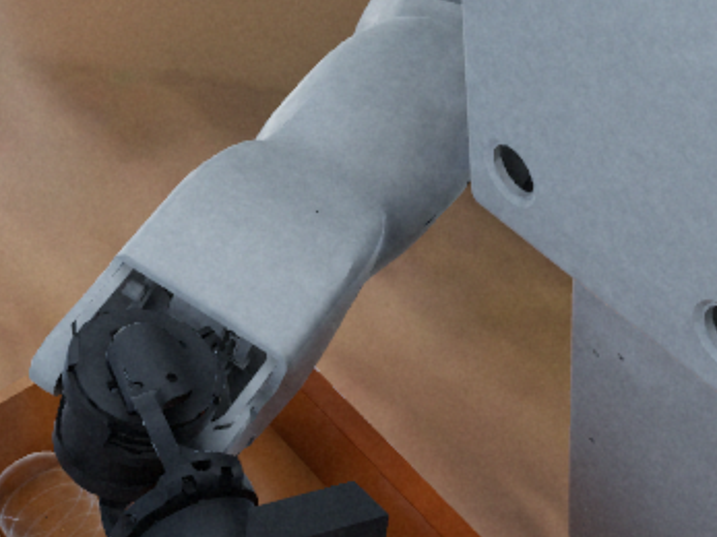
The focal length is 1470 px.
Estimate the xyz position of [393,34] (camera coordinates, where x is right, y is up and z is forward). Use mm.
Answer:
(17, 125, 805)

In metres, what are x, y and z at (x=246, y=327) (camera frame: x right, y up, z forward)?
(-0.048, -0.025, 0.631)

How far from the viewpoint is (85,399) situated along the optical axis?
1.914 feet

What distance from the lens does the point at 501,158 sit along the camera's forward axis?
0.646m

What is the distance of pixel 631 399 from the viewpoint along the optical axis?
2.559ft

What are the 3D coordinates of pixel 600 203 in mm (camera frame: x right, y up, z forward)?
(92, 24, 588)

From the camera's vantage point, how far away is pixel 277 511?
493mm

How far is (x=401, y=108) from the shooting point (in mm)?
757

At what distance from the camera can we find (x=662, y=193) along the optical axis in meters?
0.550

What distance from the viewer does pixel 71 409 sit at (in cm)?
59.9

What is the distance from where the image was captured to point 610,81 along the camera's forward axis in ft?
1.775

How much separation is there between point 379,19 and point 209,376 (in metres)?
0.334

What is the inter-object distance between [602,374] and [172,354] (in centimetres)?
28.0

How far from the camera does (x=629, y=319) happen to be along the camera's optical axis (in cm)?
61.4
